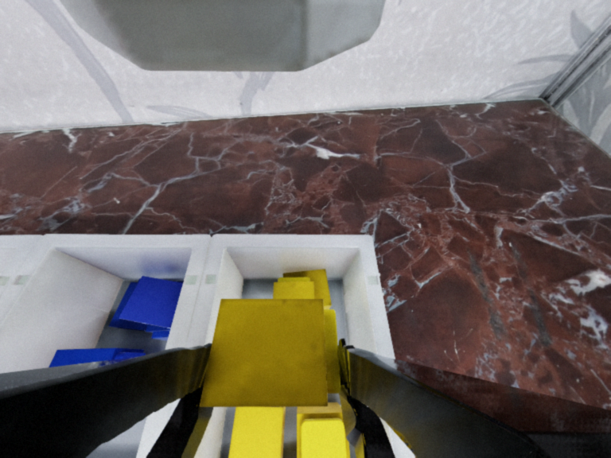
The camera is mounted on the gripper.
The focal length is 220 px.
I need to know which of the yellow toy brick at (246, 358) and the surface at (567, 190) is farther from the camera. It's the surface at (567, 190).
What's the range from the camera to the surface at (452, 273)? Around 23.5cm.
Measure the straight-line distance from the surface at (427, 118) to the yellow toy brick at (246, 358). Around 44.3cm.
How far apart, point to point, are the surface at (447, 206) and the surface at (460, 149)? It comes to 12.3cm.
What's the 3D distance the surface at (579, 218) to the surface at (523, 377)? Best guess: 22.8cm.
